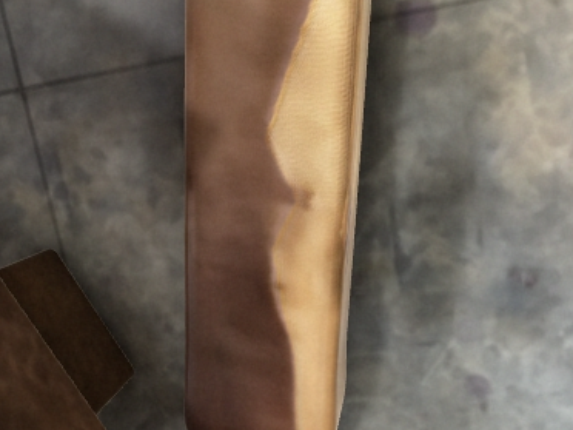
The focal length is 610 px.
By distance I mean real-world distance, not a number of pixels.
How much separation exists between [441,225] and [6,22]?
214mm

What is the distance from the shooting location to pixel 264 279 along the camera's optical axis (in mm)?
230

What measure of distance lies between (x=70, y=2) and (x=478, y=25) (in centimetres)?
17.5

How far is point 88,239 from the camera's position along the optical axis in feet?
0.965

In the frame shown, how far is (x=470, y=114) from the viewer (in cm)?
26.3

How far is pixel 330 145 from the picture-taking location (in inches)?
8.58

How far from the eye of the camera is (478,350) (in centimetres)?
27.7

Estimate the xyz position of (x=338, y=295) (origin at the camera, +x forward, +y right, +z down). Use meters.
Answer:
(0.227, 0.019, 0.030)

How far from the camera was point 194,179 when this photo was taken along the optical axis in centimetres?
23.1

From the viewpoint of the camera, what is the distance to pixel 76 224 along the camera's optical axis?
29.4cm

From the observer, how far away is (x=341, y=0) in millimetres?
211

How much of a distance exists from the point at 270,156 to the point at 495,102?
0.338 ft

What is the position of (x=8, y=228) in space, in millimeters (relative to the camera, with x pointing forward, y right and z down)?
(299, -136, 7)

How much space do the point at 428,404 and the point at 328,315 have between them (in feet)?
0.303

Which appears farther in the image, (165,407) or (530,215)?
(165,407)

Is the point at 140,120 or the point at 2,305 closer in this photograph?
the point at 2,305

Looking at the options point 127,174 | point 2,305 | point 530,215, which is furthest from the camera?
point 127,174
